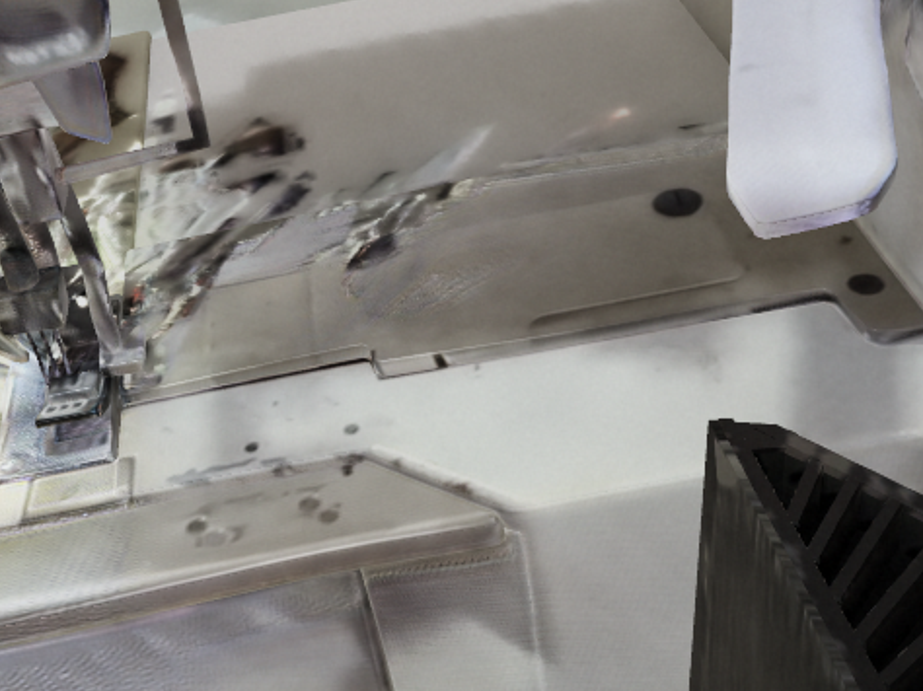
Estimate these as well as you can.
If the end effector should aim straight at the white lever at (801, 162), what in-plane move is needed in centimetres? Reply in plain English.
=> About 6.5 cm to the right and 0.5 cm up.
What would it take, sideways and vertically, for the arm to point at the point at (497, 641) in centimetres? Reply in plain English.
=> Just 3.8 cm to the right and 13.3 cm down.
How much reach is still needed along the approach axis to get level with the white lever at (801, 162) in centimetres? Reply in plain English.
=> Close to 7.5 cm.
Compute the depth of the point at (497, 641) in camera coordinates. Use centimetres. Reply in plain English.
=> That's 29.5 cm.
